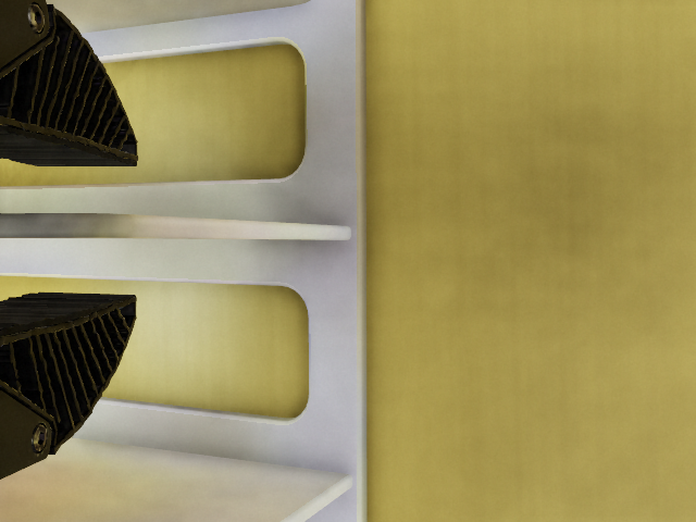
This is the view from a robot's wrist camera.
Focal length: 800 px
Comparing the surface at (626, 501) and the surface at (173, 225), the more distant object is the surface at (626, 501).
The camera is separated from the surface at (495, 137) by 25.8 centimeters.
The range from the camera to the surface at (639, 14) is 23.8 centimeters.
